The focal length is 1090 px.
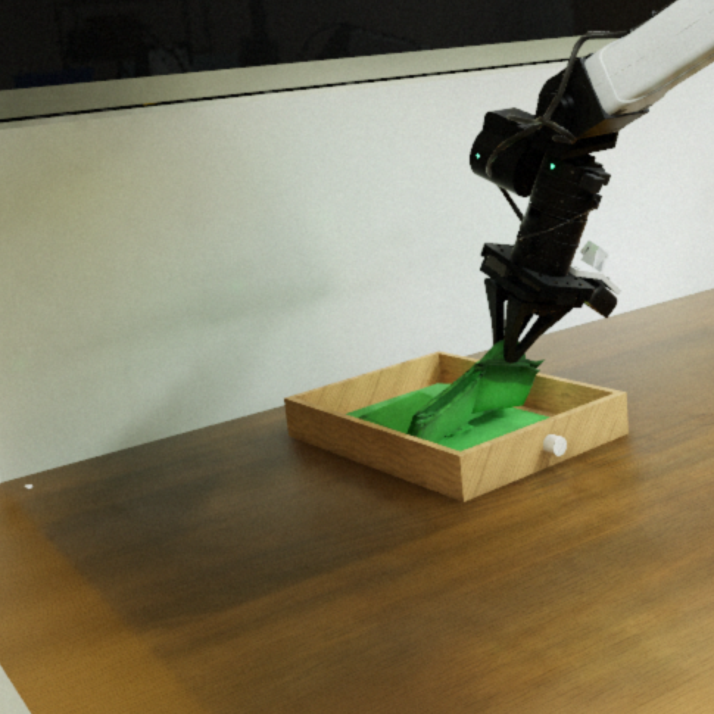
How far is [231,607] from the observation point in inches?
32.06

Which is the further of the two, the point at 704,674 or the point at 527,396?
the point at 527,396

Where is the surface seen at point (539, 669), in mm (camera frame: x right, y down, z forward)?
(115, 196, 688)

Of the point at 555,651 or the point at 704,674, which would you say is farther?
the point at 555,651

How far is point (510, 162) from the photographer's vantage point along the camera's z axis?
3.312 feet

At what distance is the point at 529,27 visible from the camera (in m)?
1.448

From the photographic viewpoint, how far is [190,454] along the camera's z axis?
1159 mm

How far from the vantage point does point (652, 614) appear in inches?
28.98

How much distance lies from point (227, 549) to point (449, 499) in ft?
0.653

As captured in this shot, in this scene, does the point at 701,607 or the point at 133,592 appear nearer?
the point at 701,607

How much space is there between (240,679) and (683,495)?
16.41 inches

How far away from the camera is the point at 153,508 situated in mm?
1021

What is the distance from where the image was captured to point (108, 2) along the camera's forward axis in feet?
3.804

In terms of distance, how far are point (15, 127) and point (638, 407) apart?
71.1 cm

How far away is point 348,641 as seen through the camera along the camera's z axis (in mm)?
748

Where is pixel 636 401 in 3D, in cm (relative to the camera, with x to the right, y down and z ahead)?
(30.2, 4.8, 117.0)

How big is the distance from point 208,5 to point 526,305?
518 mm

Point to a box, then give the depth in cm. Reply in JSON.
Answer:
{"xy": [532, 448], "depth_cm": 99.6}
